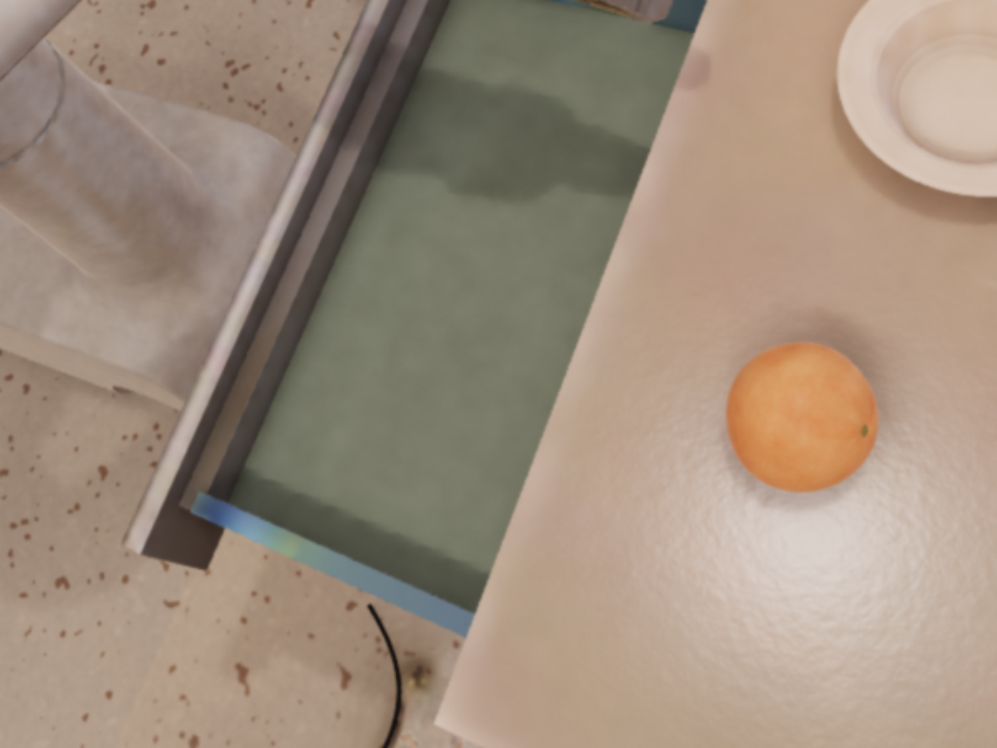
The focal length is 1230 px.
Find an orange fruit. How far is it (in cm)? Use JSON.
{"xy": [782, 401], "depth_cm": 63.9}
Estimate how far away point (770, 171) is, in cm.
76.6
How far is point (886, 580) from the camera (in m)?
0.67
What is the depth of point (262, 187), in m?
1.57
